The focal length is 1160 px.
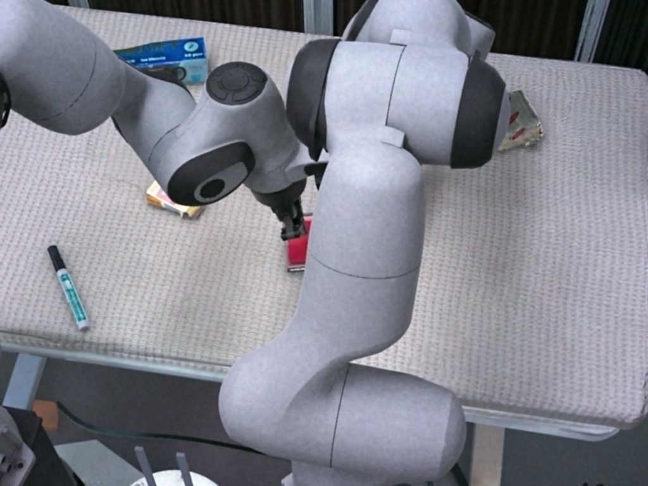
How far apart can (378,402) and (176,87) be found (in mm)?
484

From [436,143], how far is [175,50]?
2.762 feet

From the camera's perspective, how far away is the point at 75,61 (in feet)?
3.63

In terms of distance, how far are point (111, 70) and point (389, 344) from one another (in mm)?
388

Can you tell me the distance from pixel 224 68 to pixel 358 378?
40.5 centimetres

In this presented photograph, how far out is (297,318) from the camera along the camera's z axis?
1132 millimetres

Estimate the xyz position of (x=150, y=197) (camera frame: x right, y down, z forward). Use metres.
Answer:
(-0.258, -0.068, 1.726)

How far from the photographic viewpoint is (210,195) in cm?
135.7

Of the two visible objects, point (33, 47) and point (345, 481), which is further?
point (345, 481)

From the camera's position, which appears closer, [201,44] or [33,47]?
[33,47]

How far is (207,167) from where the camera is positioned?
1.32m

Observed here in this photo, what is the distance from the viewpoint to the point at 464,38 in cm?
117.6

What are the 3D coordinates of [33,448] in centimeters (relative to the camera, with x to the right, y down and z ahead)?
(-39.8, 28.1, 158.5)

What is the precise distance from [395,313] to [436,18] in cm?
29.5

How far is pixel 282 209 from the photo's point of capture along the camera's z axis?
1496 mm

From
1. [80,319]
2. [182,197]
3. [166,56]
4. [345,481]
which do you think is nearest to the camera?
[345,481]

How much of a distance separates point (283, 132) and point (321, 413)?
38.1cm

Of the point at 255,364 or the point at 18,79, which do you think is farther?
the point at 255,364

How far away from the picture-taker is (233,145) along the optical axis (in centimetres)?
133.4

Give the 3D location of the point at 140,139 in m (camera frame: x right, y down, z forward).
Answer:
(-0.217, -0.122, 1.367)

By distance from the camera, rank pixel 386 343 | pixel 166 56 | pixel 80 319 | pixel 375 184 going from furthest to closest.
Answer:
pixel 166 56, pixel 80 319, pixel 386 343, pixel 375 184

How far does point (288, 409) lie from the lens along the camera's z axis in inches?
44.89

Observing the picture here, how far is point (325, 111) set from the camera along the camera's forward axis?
108.4cm
